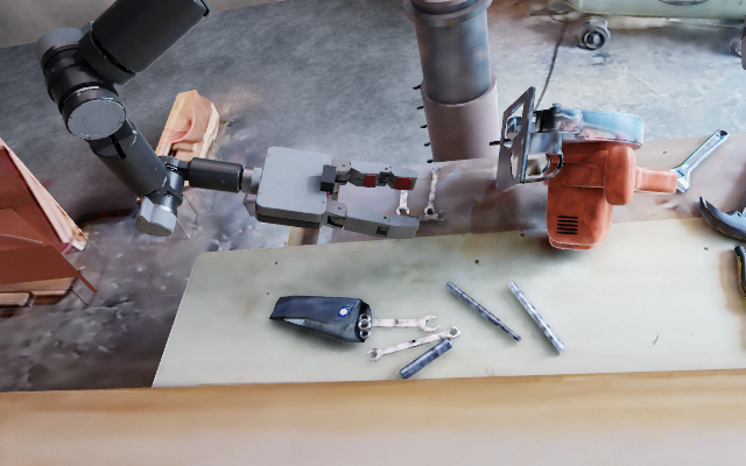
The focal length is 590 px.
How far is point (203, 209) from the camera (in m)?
2.38
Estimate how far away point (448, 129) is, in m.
1.23
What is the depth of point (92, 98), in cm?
72.1
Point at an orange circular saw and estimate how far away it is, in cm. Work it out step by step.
Location: (599, 163)
Edges: (517, 97), (619, 206)
Size in the image = sqrt((619 - 517)**2 + (206 - 97)**2) = 149 px
True size ~ 21.9 cm
Distance = focal length * true size / size in the image = 590 * 21.9 / 149 = 86.7 cm
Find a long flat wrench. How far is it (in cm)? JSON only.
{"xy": [399, 324], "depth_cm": 95.4}
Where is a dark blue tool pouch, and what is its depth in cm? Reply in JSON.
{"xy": [356, 317], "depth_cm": 95.3}
